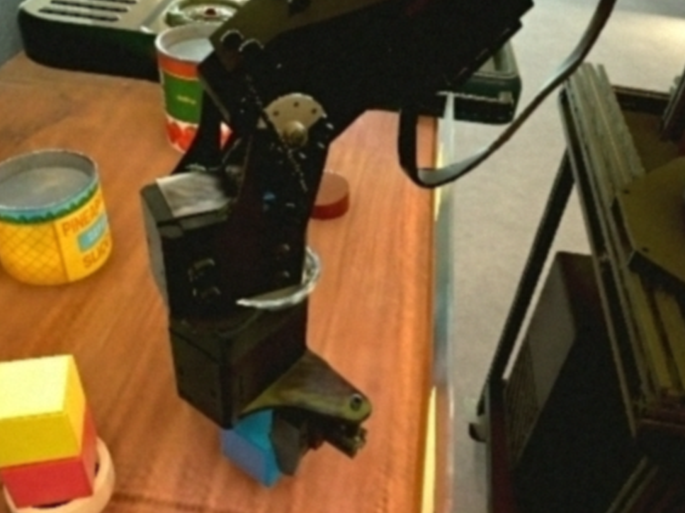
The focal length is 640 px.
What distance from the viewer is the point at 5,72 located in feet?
1.94

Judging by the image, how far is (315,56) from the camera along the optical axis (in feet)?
0.56

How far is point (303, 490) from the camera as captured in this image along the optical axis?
11.78 inches

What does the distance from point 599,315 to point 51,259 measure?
579 millimetres

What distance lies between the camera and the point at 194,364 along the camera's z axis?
223mm

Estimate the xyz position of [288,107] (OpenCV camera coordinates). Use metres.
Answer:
(-0.015, -0.040, 0.174)

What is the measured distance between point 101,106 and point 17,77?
92 mm

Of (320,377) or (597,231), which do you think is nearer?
(320,377)

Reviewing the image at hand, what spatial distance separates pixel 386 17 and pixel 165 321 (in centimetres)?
26.2

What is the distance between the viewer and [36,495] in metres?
0.26

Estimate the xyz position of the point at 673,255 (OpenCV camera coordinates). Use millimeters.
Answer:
(219, -1, 414)

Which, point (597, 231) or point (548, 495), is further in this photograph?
point (548, 495)

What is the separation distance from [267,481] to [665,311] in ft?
0.89

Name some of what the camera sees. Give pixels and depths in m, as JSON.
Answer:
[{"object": "red cube", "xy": [70, 486], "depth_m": 0.264}]

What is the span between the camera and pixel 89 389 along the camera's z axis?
1.098 feet

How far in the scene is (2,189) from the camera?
38.4cm

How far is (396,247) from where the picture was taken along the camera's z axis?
442mm

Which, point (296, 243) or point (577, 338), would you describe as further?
point (577, 338)
